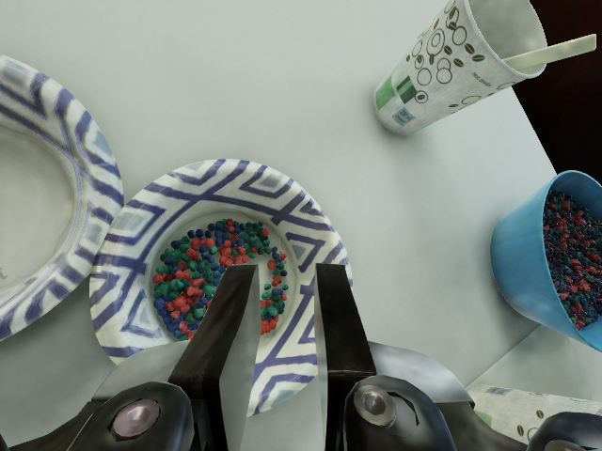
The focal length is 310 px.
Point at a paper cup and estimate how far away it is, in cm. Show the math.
Location: (470, 61)
Edges: (434, 16), (474, 103)
Apparent size = √((474 − 434)² + (103 − 16)²) = 96 px
Actual size ≈ 7.1 cm
Depth = focal length × actual size ÷ apparent size = 310 × 7.1 ÷ 96 = 22.9 cm
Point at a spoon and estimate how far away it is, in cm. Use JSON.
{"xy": [532, 55], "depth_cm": 22.3}
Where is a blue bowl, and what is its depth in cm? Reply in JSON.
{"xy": [525, 258], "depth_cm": 27.8}
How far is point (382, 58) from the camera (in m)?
0.323
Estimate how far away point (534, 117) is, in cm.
81.6
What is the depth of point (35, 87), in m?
0.156
